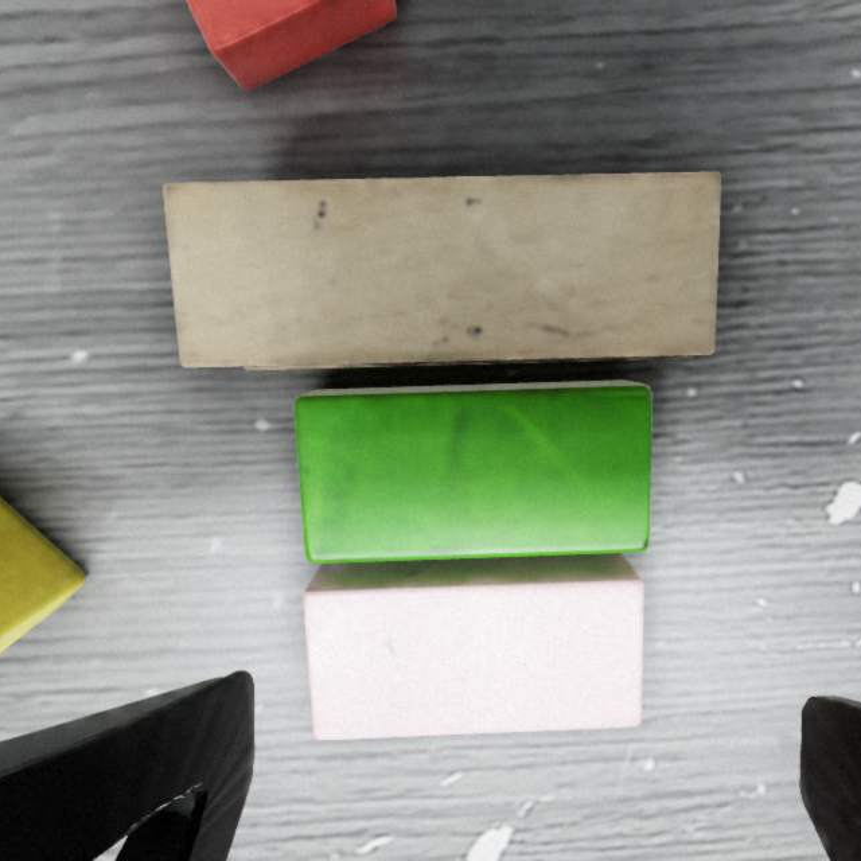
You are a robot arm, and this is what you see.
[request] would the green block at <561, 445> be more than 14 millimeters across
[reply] Yes
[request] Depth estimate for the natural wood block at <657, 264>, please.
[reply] 83 millimeters
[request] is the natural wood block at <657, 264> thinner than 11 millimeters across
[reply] No
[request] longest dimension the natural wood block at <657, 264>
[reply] 75 millimeters
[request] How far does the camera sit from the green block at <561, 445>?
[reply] 101 millimeters
